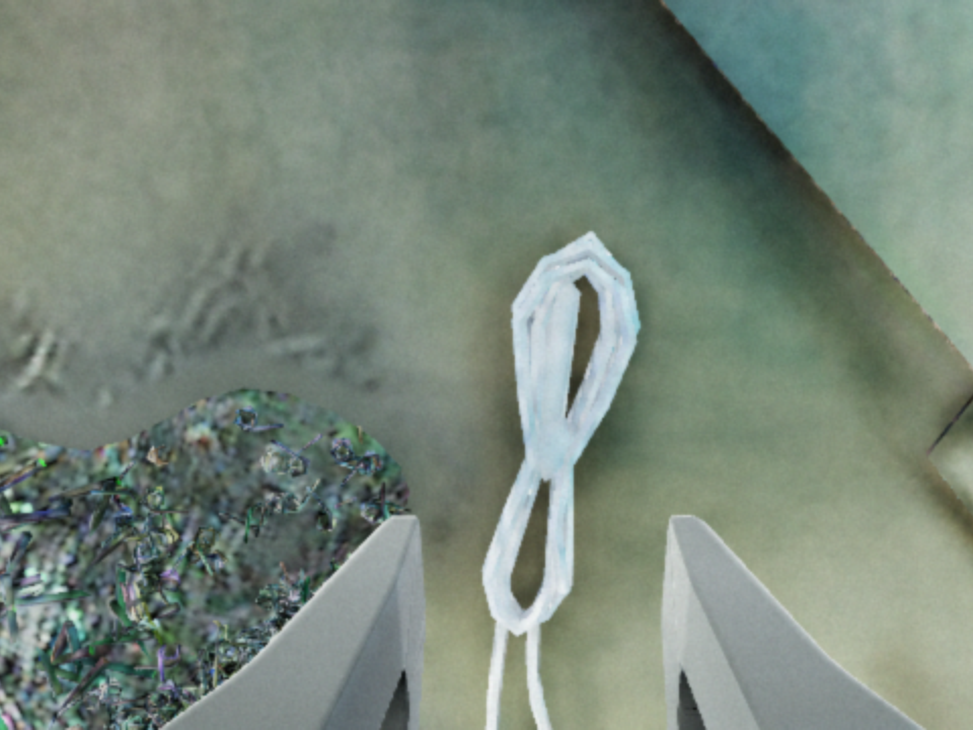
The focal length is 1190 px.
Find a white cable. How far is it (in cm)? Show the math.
Location: (542, 384)
Edges: (531, 709), (586, 233)
Span in pixels = √((586 − 531)² + (709 − 233)²) = 479 px
Actual span ≈ 6.5 cm
Depth = focal length × actual span ÷ span in pixels = 1190 × 6.5 ÷ 479 = 16.1 cm
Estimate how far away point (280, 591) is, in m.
0.155
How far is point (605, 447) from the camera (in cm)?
15.6
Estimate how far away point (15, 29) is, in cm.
14.1
